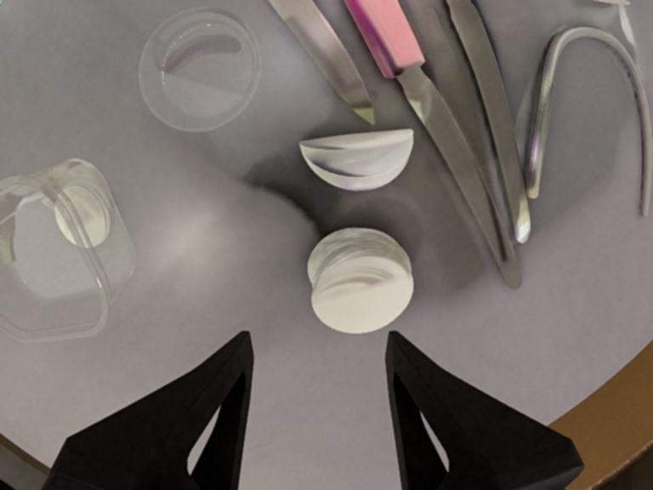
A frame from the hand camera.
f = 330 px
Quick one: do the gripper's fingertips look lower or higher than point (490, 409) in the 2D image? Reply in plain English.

The gripper's fingertips are higher in the 2D image.

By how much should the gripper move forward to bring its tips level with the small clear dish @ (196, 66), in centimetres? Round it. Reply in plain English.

Around 7 cm to go.

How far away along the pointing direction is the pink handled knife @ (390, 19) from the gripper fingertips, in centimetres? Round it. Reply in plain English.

Approximately 6 cm.

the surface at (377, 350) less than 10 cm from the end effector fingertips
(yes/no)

no

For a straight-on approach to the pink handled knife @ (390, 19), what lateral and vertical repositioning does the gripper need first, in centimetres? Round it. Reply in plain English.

Move 3 cm right and 12 cm up to align with the pink handled knife @ (390, 19).

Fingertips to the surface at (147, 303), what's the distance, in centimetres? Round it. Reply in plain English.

15 cm, roughly.

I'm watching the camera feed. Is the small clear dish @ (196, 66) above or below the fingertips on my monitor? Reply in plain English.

In the image, the small clear dish @ (196, 66) is above the fingertips.

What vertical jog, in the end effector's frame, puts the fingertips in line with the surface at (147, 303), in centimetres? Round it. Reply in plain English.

The TCP, moving up or down in the gripper frame to center on the surface at (147, 303), needs to go 4 cm down.

